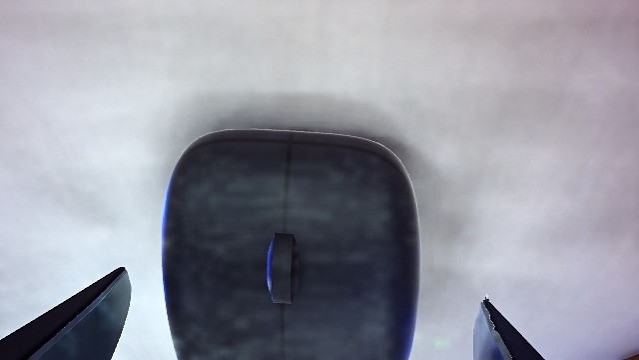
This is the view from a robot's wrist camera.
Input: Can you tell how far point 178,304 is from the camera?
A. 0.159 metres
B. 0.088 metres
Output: B
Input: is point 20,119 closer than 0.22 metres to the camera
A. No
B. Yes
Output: B
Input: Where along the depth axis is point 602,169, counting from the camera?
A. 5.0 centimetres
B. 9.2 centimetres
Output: B
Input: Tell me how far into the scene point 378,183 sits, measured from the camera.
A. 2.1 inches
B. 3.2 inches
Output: B
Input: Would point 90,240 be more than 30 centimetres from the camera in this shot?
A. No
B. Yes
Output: A
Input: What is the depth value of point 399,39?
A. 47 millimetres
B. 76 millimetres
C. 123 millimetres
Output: B
